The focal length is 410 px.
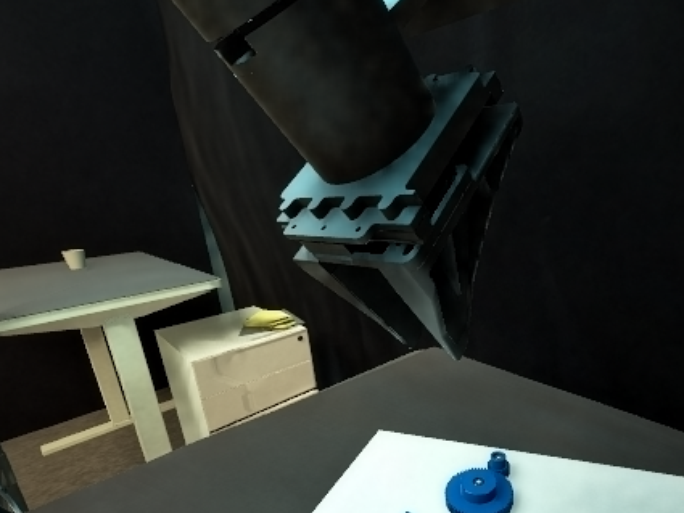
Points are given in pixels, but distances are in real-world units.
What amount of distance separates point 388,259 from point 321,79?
6.0 centimetres

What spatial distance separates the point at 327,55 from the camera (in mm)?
136

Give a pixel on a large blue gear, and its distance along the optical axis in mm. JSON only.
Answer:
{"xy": [461, 489], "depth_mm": 328}

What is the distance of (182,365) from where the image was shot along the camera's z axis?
1.574m

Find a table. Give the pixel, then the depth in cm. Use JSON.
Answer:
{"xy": [124, 290], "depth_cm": 151.9}

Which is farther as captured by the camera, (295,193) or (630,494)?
(630,494)

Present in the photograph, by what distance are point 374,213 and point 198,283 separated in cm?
143.7

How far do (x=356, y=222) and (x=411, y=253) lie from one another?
0.024 meters

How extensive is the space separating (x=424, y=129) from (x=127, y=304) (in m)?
1.422

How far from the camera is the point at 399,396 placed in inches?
21.76

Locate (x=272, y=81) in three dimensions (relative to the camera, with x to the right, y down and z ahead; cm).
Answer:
(-1.8, -5.3, 14.4)

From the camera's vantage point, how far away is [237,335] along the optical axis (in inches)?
65.35

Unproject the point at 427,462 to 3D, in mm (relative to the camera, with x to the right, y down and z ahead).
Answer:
(90, 217, 395)

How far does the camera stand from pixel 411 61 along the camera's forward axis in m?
0.154

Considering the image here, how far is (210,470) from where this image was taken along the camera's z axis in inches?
18.59

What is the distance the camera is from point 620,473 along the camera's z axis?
31.4 centimetres

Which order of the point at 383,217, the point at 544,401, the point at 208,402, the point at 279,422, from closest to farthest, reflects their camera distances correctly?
the point at 383,217 → the point at 544,401 → the point at 279,422 → the point at 208,402

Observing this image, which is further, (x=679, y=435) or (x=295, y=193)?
(x=679, y=435)

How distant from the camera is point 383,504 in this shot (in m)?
0.353
